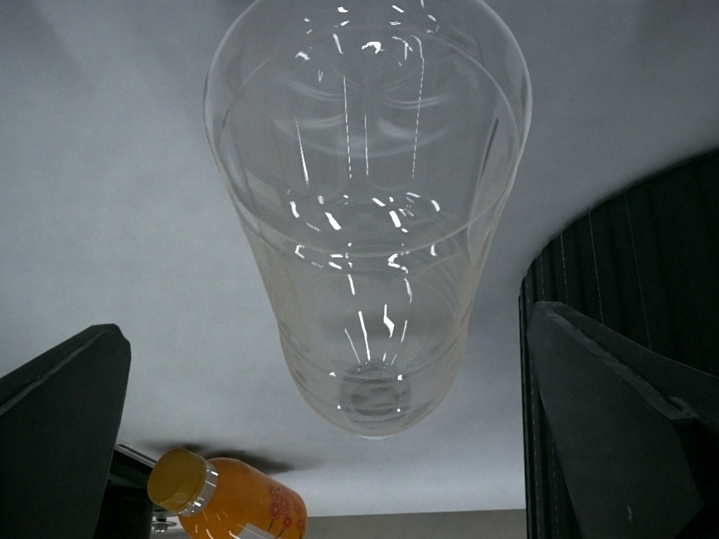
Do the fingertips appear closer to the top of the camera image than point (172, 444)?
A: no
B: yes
B
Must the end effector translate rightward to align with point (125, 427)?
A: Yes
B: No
B
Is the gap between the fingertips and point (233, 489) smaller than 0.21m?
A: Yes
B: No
B
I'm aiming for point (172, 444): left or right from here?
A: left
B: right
A
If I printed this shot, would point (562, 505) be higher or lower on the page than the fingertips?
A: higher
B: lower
B
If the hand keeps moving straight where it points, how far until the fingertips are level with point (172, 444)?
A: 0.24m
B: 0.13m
B
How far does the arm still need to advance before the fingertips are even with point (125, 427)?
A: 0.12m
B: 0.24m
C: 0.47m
A
